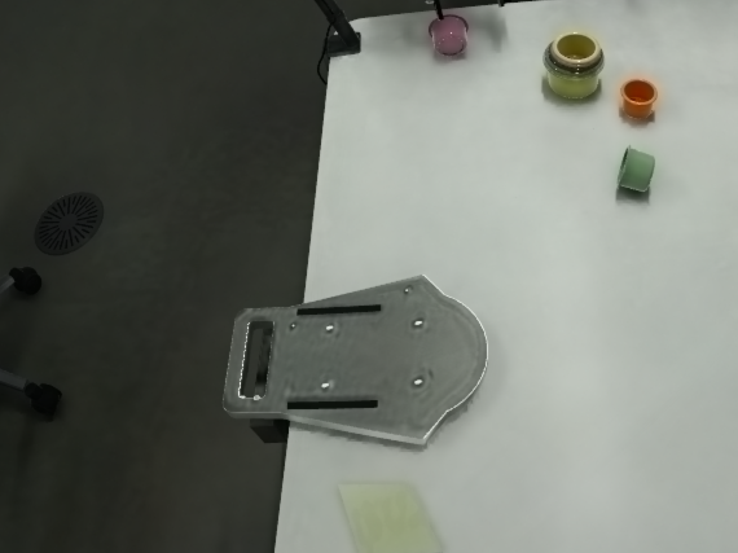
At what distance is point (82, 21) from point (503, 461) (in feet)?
7.654

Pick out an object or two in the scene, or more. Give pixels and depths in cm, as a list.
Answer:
- sticky note (380, 536): 67.6 cm
- grey metal plate (433, 349): 76.0 cm

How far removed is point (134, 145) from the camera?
6.378ft

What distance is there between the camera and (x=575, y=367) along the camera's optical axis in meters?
0.739

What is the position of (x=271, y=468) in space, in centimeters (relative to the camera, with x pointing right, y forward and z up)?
(-18.4, 137.5, -37.8)

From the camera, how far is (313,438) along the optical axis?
0.746 meters

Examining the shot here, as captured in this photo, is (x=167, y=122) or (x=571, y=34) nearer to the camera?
(x=571, y=34)

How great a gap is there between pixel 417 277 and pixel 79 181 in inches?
55.84

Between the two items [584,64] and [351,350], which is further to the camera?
[584,64]

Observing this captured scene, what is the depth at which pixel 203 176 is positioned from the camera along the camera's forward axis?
182.9 centimetres

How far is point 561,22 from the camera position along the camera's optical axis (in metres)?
1.027

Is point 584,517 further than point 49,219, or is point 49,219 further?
point 49,219

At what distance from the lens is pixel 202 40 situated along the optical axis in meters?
2.160

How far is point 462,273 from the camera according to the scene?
82.5 centimetres

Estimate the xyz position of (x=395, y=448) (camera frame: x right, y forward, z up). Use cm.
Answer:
(2.9, 72.6, -17.6)

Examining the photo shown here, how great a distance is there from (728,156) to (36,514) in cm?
143.7

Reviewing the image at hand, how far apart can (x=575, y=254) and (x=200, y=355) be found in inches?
37.99

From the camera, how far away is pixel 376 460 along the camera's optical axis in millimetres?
723
